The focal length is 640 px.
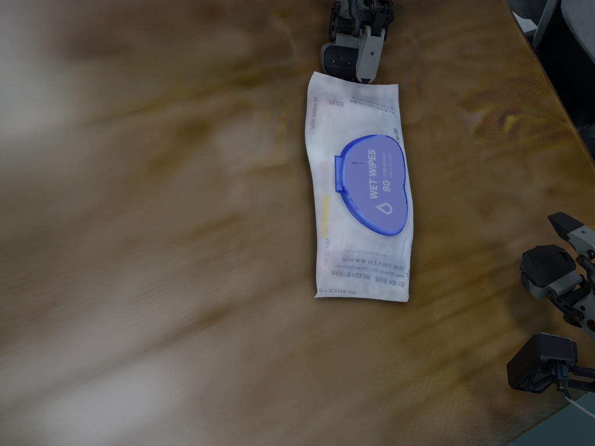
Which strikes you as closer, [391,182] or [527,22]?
[391,182]

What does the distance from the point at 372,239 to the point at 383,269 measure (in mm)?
33

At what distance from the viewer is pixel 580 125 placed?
1.198 metres

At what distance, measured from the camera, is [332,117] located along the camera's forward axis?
2.186ft

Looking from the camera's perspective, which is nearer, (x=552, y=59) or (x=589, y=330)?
(x=589, y=330)

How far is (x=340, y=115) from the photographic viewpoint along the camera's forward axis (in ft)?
2.201

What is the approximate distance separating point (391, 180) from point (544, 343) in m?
0.213

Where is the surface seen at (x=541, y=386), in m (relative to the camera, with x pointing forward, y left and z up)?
(0.580, -0.221, -0.148)

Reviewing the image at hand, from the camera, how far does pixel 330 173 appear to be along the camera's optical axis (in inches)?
25.10

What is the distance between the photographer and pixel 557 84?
4.013 ft

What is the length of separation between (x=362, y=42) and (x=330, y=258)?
22.3cm

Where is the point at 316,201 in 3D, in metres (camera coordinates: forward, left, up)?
(0.637, -0.019, 0.022)

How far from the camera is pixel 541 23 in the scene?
1.105 metres

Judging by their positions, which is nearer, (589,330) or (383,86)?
(589,330)

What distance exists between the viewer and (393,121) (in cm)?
69.5

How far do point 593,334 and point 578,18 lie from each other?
437mm

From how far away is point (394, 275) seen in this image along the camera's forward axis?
640 millimetres

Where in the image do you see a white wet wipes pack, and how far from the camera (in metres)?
[374, 211], 0.629 metres
